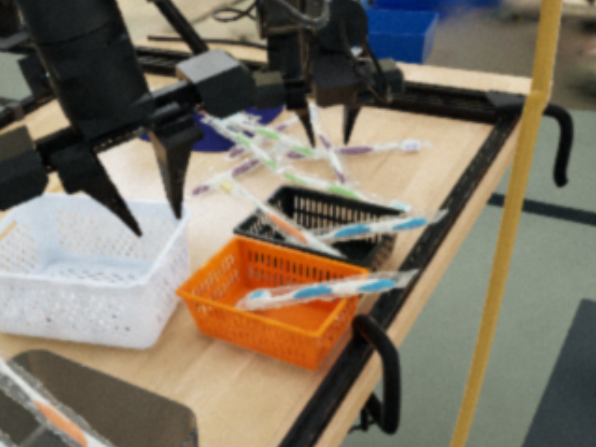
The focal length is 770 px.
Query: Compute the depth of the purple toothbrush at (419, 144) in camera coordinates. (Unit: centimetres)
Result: ~106.3 cm.
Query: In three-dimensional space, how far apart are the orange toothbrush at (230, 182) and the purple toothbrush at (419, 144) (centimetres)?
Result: ~32.8 cm.
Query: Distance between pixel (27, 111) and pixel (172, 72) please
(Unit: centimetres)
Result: ~25.7 cm.
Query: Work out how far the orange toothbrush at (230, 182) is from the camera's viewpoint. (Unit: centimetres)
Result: ~84.9 cm.
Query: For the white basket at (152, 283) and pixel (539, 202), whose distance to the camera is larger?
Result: Pixel (539, 202).
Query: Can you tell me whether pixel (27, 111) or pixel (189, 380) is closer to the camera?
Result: Pixel (189, 380).
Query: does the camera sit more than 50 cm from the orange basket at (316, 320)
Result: Yes.
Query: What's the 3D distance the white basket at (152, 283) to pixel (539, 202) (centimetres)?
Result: ~184.5 cm.
